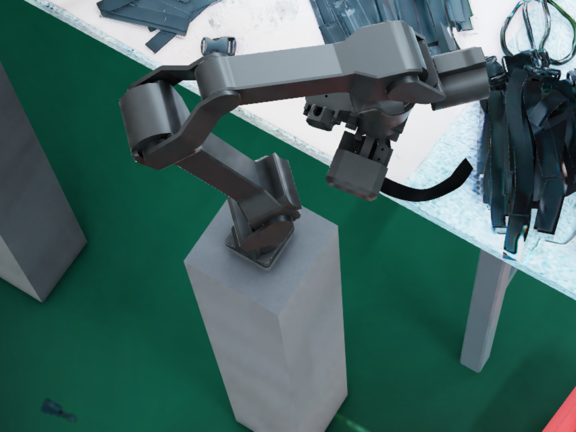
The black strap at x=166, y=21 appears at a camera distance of 1.87 m.
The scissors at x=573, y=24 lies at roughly 1.83 m from the camera.
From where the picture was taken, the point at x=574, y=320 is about 2.45 m away.
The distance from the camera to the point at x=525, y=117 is 1.74 m.
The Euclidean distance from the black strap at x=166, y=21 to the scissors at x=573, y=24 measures 0.54 m.
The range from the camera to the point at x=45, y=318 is 2.50 m.
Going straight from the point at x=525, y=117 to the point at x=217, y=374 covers 0.91 m.
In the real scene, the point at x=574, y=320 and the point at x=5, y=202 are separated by 1.00 m, point to point.
